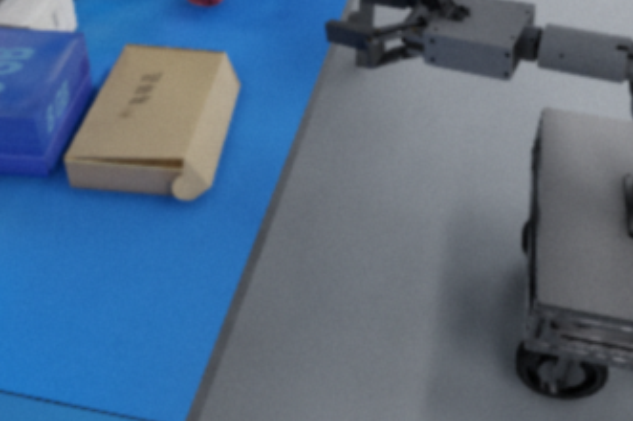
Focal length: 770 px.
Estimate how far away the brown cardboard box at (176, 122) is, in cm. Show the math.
Real span ~ 18.5 cm
Edge pixels: (88, 113), (227, 128)
Span in the image = sqrt((227 - 88)**2 + (128 - 113)**2) = 140 px
Distance from the camera = focal length * real span / span in the image = 770 * 18.5 / 140 = 101.8 cm
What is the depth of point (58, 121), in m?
1.02
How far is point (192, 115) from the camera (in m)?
1.03
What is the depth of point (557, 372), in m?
1.57
